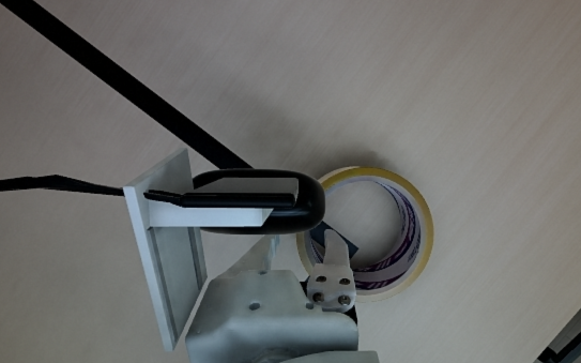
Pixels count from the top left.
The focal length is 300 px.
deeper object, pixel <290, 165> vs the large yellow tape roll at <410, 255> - pixel <290, 165>
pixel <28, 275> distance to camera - 260 mm
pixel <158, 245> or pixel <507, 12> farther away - pixel <507, 12>
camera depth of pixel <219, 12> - 240 mm
